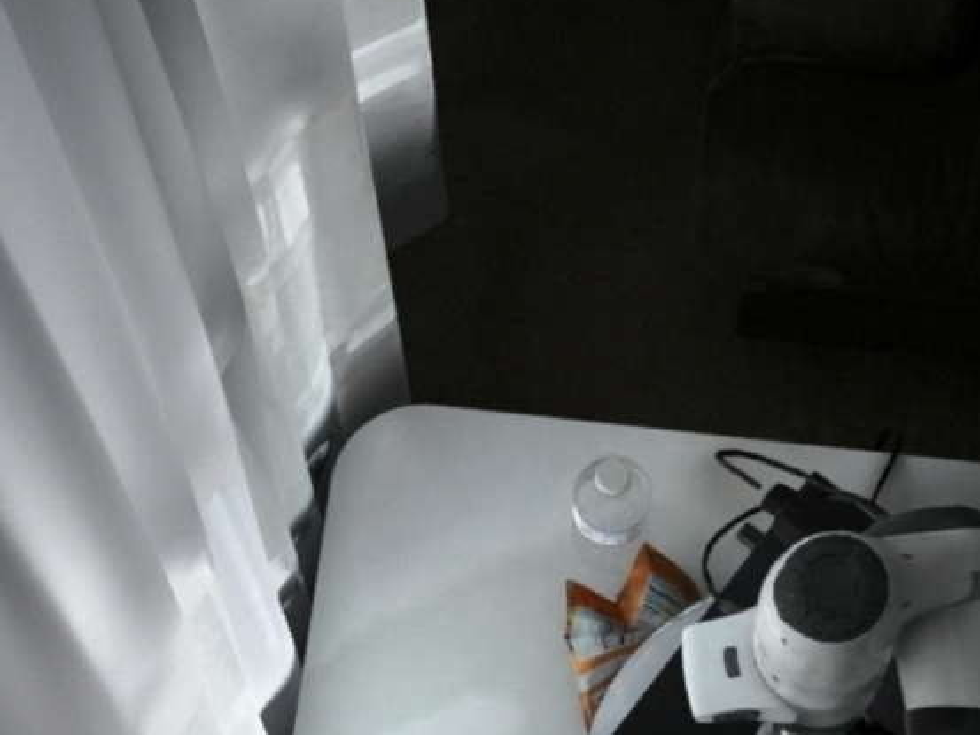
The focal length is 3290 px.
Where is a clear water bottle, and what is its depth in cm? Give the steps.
Pixel: (614, 544)
Endpoints: (574, 511), (650, 515)
Apparent size = √((650 - 574)² + (515 - 511)²) = 76 px
True size ≈ 6.2 cm
Distance = focal length × true size / apparent size = 3290 × 6.2 / 76 = 268.4 cm
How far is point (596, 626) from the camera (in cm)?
269.8
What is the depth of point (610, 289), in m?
3.634
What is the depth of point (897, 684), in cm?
252.6
